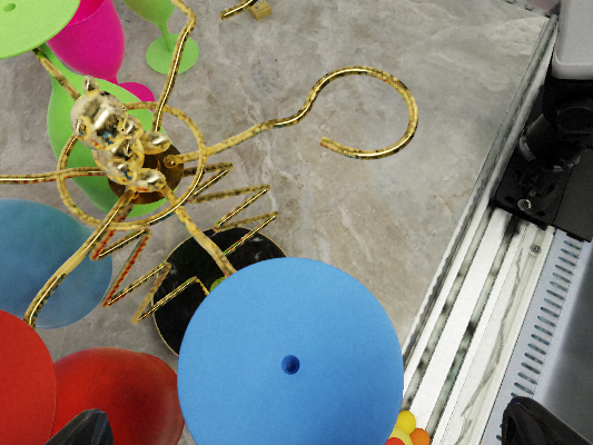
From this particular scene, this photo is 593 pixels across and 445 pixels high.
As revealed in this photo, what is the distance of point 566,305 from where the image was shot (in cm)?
45.9

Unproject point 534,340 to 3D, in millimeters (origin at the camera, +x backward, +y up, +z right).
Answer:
(-445, -124, 249)

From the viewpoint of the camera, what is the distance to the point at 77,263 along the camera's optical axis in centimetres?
16.4

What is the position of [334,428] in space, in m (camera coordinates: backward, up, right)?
(-0.133, -0.065, 0.012)

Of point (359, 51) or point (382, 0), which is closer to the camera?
point (359, 51)

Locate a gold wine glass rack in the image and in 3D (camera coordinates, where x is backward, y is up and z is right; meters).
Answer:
[100, 119], at (-0.150, 0.037, -0.070)

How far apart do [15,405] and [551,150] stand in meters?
0.534

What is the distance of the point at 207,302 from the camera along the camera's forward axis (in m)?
0.147

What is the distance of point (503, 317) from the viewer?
45.2 centimetres

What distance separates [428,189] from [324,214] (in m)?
0.132

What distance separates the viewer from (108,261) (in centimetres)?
32.0

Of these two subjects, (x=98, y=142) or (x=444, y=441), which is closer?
(x=98, y=142)

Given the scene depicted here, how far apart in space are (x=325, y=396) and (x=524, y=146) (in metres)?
0.481

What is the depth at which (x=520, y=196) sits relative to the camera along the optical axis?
1.625 feet

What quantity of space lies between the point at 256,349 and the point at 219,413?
23 mm

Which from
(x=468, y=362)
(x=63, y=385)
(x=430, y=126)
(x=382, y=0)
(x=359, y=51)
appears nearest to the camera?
(x=63, y=385)

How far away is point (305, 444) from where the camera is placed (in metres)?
0.131

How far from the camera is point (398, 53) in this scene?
0.596 metres
